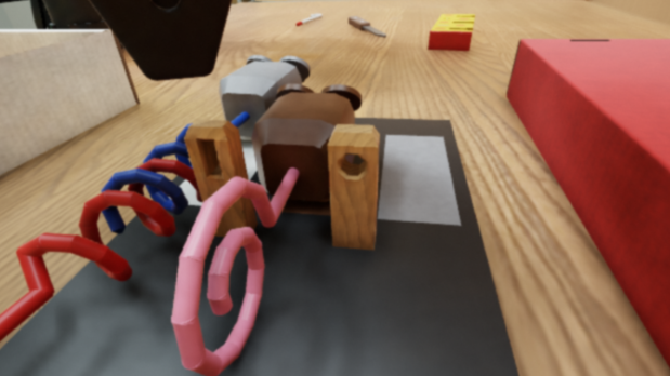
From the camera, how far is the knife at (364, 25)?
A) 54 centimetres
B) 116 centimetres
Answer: A)
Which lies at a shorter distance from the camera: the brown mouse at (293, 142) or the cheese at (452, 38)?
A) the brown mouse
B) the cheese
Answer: A)
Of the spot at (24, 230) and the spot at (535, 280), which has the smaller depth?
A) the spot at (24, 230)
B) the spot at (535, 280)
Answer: B)
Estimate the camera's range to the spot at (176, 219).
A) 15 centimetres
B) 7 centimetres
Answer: A)
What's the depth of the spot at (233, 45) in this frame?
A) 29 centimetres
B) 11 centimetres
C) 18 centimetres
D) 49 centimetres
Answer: D)
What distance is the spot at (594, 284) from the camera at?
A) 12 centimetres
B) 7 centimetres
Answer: A)
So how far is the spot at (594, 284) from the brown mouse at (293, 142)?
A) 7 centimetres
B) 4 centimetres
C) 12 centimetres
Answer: C)
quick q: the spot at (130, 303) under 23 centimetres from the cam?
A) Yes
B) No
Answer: A)
